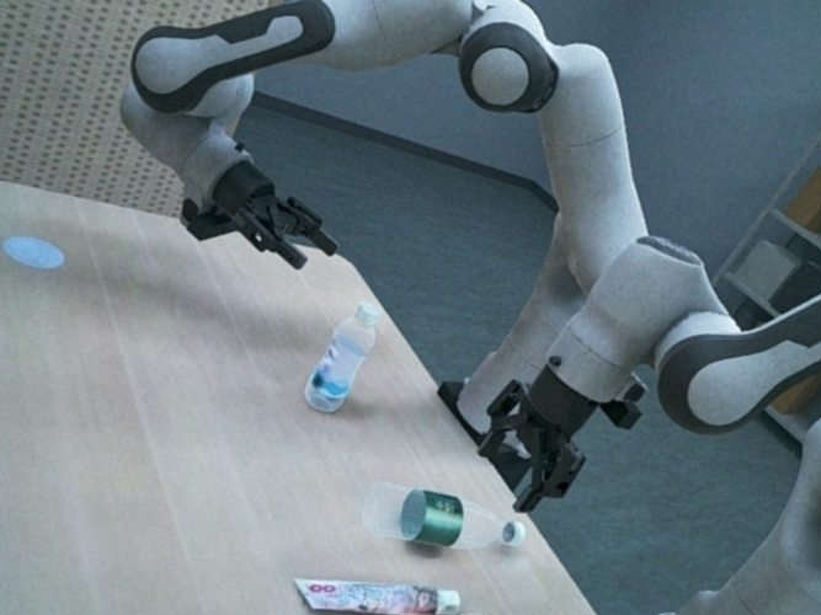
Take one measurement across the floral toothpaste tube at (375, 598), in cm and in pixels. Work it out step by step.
Physical size ≈ 15.0 cm
Endpoints: (302, 594), (437, 602)
Size in pixels = √((437 - 302)² + (602 - 594)²) = 135 px
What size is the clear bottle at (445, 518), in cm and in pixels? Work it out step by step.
Physical size ≈ 20.8 cm
Endpoints: (361, 504), (514, 531)
Size in pixels = √((514 - 361)² + (531 - 504)²) = 155 px
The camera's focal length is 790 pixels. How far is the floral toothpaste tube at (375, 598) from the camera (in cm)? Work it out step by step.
Depth = focal length · physical size / size in pixels = 790 · 15.0 / 135 = 87.8 cm
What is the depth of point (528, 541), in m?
1.113
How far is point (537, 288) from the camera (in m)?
1.206
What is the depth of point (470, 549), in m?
1.036
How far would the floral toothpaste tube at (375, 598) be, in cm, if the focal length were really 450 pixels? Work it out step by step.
Depth = focal length · physical size / size in pixels = 450 · 15.0 / 135 = 50.0 cm
